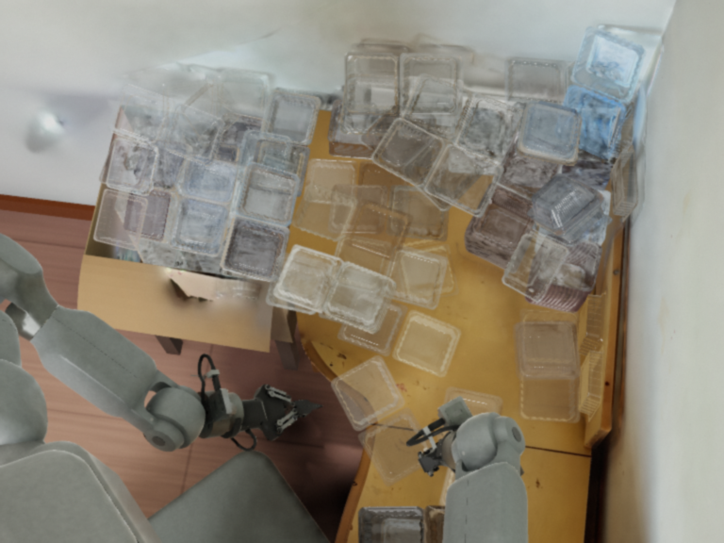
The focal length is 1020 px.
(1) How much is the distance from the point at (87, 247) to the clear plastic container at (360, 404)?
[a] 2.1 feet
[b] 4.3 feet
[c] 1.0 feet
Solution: [a]
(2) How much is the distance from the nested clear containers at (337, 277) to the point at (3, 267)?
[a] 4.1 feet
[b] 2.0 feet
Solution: [b]
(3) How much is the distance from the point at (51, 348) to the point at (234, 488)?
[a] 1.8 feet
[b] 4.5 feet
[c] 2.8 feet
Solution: [c]
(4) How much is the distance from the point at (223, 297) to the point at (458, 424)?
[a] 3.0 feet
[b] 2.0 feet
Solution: [b]
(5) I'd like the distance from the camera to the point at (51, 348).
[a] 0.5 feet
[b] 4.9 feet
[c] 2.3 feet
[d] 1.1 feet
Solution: [b]
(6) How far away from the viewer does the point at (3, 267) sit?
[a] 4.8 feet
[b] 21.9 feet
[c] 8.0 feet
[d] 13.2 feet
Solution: [a]
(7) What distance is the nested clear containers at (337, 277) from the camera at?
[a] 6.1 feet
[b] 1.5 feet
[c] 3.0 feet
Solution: [a]
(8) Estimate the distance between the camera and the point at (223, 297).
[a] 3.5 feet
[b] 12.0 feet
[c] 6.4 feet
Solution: [c]
